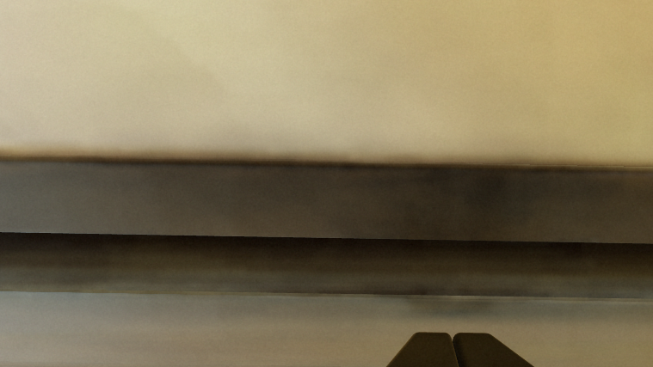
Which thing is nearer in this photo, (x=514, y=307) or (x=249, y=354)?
(x=514, y=307)

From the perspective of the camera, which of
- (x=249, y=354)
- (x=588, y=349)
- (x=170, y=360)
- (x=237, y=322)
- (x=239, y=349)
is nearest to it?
(x=237, y=322)

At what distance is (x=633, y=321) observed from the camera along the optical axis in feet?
0.364

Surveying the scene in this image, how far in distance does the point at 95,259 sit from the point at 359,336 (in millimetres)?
64

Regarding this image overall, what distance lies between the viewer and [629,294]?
89 mm

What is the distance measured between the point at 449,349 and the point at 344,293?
1.6cm

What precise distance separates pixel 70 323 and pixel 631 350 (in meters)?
0.099

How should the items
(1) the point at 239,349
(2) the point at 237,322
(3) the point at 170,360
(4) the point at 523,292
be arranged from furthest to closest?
1. (3) the point at 170,360
2. (1) the point at 239,349
3. (2) the point at 237,322
4. (4) the point at 523,292

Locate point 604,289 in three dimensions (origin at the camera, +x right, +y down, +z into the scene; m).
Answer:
(0.026, 0.010, 0.089)

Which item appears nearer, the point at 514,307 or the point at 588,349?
the point at 514,307

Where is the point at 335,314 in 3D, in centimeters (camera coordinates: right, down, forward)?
(0.1, 1.5, 10.9)

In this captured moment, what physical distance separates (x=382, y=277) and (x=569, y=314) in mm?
26

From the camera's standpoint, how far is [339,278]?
9.0 centimetres

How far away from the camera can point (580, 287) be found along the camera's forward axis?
0.089 m

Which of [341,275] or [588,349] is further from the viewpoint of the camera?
[588,349]

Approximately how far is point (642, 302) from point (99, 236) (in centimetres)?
5.2

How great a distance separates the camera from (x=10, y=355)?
24.3 centimetres

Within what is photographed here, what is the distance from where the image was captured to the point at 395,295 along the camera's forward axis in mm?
90

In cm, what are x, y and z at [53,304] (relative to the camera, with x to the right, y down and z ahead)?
(-2.9, 1.3, 10.4)

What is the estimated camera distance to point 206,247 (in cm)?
9.2

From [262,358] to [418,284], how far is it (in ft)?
0.504

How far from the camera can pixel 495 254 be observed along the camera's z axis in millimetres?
91

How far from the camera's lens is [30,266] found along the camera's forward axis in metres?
0.091
